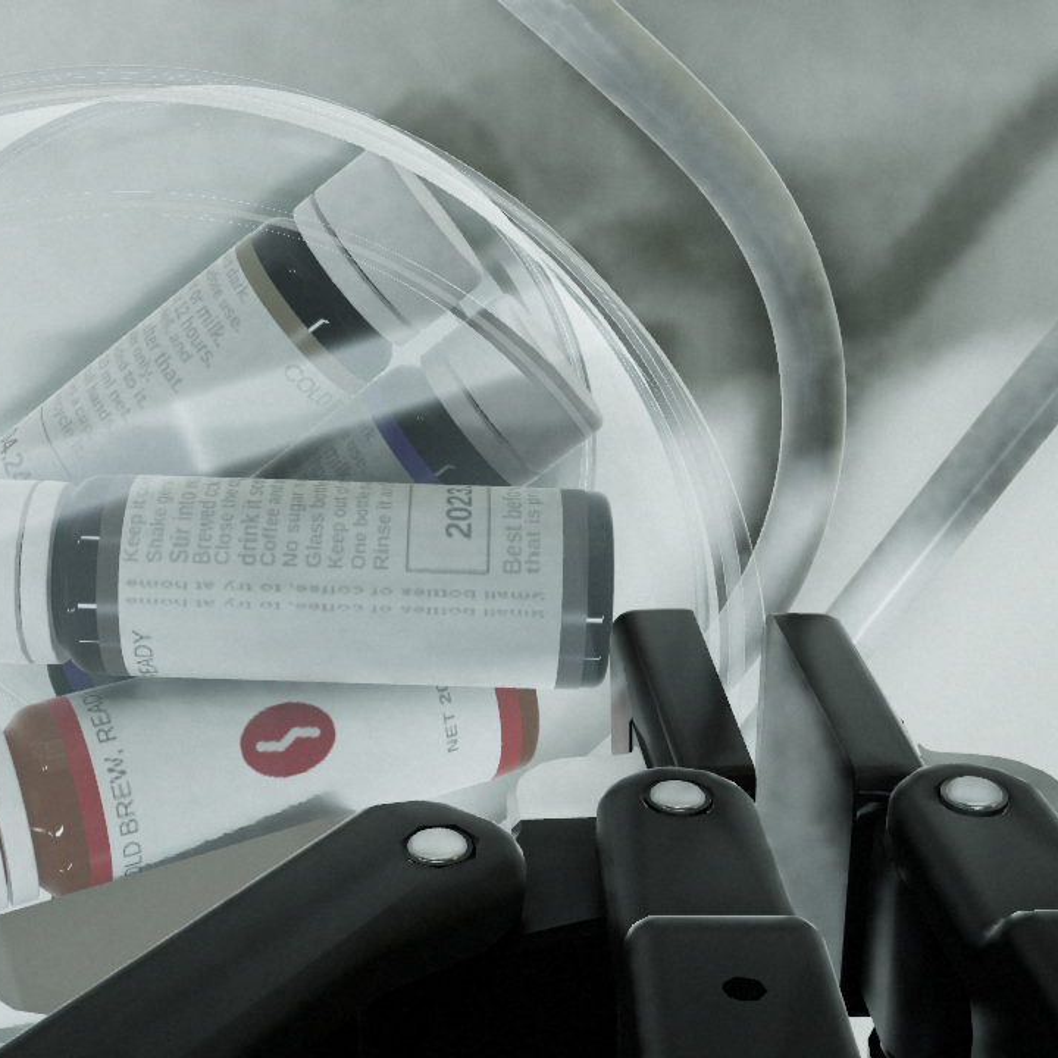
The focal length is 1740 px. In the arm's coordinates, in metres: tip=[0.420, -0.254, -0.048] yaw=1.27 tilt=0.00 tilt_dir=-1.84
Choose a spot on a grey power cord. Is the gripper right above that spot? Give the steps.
Grey power cord: pixel (1055, 369)
Going straight down, the gripper lands at: (705, 665)
Offset right in the image ≈ 0.043 m
Offset up in the image ≈ 0.025 m
Image right, in the arm's axes = (cos(yaw), sin(yaw)) = (cos(1.27), sin(1.27)) = (0.296, 0.955)
Image up, in the arm's axes = (-sin(yaw), cos(yaw)) = (-0.955, 0.296)
Move = offset right × image right + offset up × image up = 0.043 × (0.296, 0.955) + 0.025 × (-0.955, 0.296) = (-0.011, 0.048) m
New position = tip + move = (0.420, -0.254) + (-0.011, 0.048) = (0.409, -0.206) m
Distance to move = √((-0.011)² + 0.048²) = 0.049 m
Lined up (within 0.02 m)? 0.049 ≥ 0.02, so no
